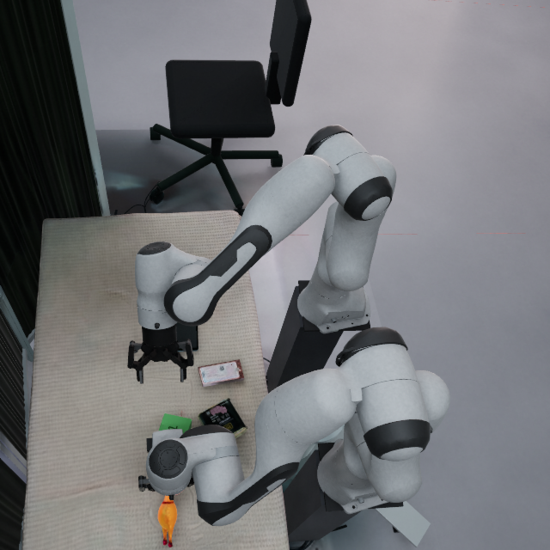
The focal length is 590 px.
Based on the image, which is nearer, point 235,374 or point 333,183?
point 333,183

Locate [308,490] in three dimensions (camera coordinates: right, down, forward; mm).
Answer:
(94, 596, 1637)

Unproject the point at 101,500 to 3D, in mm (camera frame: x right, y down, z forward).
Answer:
(-418, 545, 1429)

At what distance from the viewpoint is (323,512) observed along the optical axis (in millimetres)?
1593

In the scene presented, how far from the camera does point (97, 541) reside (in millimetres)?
1382

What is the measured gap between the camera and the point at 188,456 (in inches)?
42.57

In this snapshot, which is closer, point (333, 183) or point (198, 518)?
point (333, 183)

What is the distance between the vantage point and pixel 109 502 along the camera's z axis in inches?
56.28

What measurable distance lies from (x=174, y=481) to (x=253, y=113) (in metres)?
1.78

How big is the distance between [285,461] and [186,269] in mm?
438

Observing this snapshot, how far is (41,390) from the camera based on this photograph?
1546 millimetres

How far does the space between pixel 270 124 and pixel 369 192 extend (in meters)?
1.44

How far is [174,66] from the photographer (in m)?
2.58

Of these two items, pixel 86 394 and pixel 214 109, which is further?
pixel 214 109

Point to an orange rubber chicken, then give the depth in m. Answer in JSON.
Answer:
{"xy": [165, 510], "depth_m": 1.379}

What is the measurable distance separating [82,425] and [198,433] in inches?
20.16

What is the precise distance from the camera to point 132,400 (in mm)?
1565

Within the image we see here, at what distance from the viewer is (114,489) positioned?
1.45 meters
